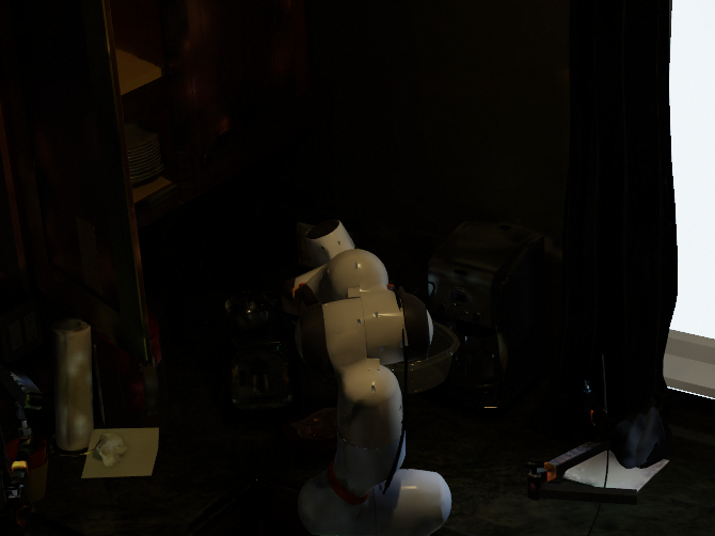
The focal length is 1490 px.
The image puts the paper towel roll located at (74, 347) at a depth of 3.1 m.
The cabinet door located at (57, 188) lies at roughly 2.6 m from the camera.
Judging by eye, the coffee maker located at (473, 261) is 3.2 m from the camera.
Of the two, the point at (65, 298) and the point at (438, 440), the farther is the point at (438, 440).
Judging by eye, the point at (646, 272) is 3.1 m from the camera.
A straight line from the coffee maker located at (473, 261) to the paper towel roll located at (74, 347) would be 0.9 m long.
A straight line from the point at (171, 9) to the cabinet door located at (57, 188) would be 0.5 m long.
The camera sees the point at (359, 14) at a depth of 3.3 m.
